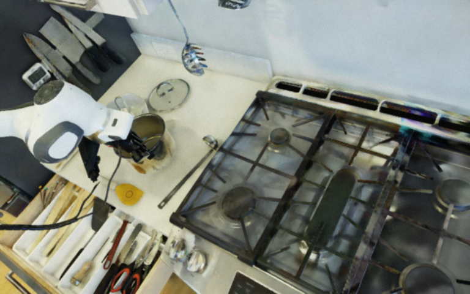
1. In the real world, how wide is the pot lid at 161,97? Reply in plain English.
11.2 centimeters
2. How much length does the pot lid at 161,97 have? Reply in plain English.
Looks like 17.3 centimeters.
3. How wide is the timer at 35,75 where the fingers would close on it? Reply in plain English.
The timer at 35,75: about 7.8 centimeters.
